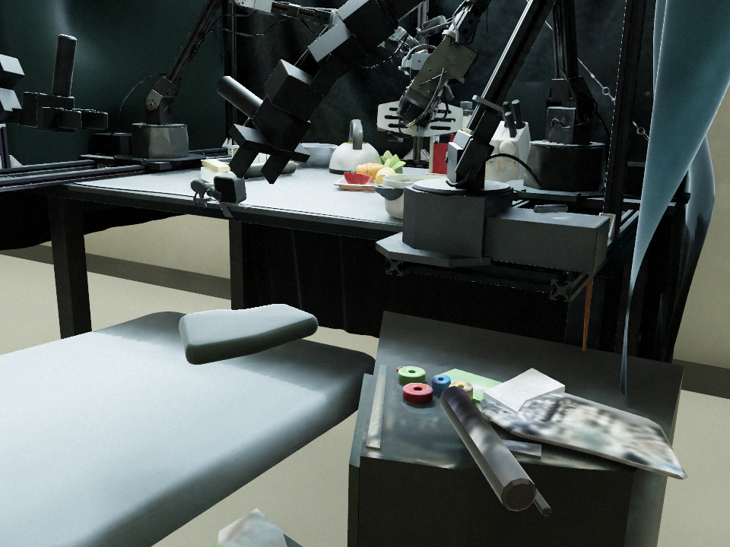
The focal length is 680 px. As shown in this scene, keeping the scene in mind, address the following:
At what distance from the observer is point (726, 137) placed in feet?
6.872

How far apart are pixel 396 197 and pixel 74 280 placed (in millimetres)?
869

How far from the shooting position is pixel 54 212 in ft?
4.855

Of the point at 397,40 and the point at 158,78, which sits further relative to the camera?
the point at 158,78

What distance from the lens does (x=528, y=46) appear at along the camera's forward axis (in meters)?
0.679

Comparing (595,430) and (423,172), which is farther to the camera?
(423,172)

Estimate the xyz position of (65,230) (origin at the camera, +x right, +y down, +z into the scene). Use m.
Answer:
(-0.649, -0.093, 1.479)

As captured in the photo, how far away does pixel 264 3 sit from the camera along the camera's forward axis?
1476mm

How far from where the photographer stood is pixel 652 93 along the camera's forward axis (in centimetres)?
148.6

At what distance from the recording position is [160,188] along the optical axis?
50.81 inches

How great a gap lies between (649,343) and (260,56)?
4.218 feet

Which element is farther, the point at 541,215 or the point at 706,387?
the point at 706,387

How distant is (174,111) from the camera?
5.958ft

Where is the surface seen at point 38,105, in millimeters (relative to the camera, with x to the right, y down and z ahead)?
(-454, -234, 947)

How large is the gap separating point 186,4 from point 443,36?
998 mm

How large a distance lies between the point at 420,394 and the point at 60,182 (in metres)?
0.909

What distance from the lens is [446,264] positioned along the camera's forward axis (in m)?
0.674
